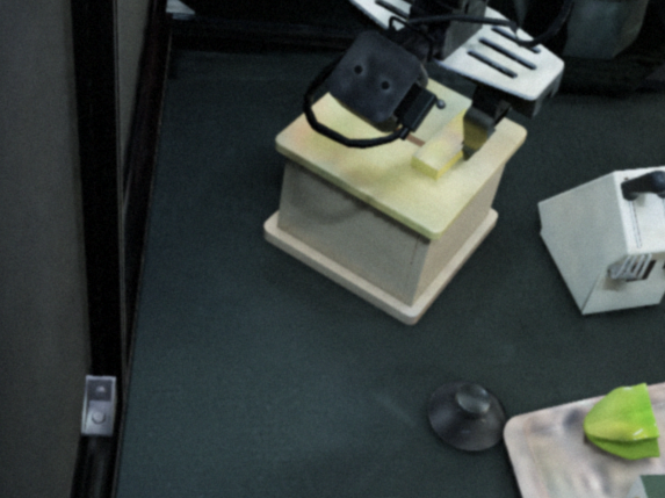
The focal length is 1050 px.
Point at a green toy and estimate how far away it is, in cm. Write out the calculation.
Pixel: (623, 425)
Edge pixels: (610, 391), (628, 459)
Apparent span = sqrt((628 - 610)^2 + (459 - 391)^2) = 70 px
Physical span ≈ 5.0 cm
Depth = focal length * physical span / apparent span = 1050 * 5.0 / 70 = 75.0 cm
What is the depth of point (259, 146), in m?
0.954
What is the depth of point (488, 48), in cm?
68.7
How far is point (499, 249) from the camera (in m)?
0.905
